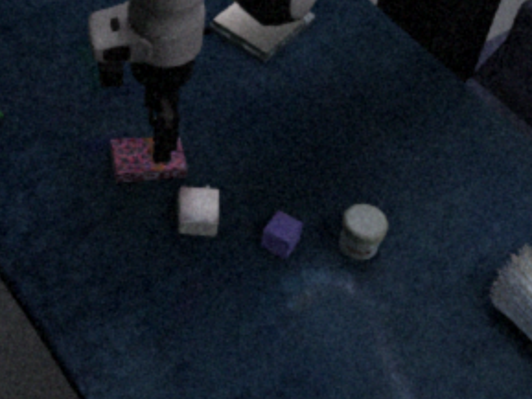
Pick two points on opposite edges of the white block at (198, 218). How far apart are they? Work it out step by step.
True span ~ 6.0 cm
Edges: (198, 188), (198, 235)
Apparent span = 235 - 188 = 47 px
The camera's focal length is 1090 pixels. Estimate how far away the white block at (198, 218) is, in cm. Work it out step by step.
Distance = focal length * true span / apparent span = 1090 * 6.0 / 47 = 139.1 cm
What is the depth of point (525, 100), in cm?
175.1
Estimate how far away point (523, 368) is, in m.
1.265
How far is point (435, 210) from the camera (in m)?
1.416
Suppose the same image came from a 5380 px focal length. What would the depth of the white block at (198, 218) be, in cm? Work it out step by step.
Distance = focal length * true span / apparent span = 5380 * 6.0 / 47 = 686.8 cm
